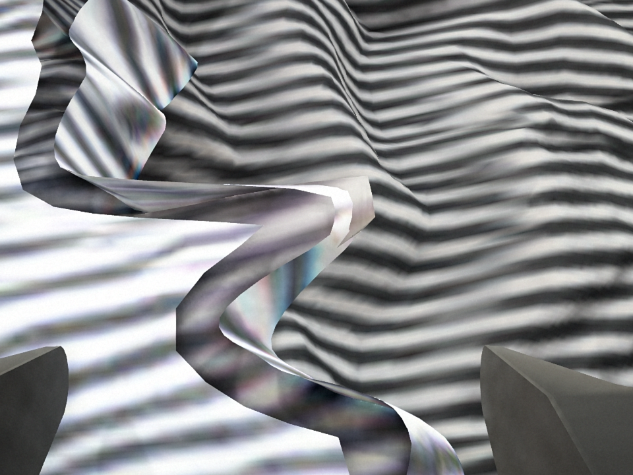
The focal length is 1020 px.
Prompt: i need the depth for the spot at pixel [553, 126]
Answer in a sentence.
Response: I'd estimate 21 cm.

Prompt: So how far away from us is the spot at pixel [358, 148] in this picture? Answer in a sentence.
Response: The spot at pixel [358, 148] sits about 20 cm away.

Prompt: Is the spot at pixel [197, 128] less than 10 cm out from the lens? True or false?
Response: False

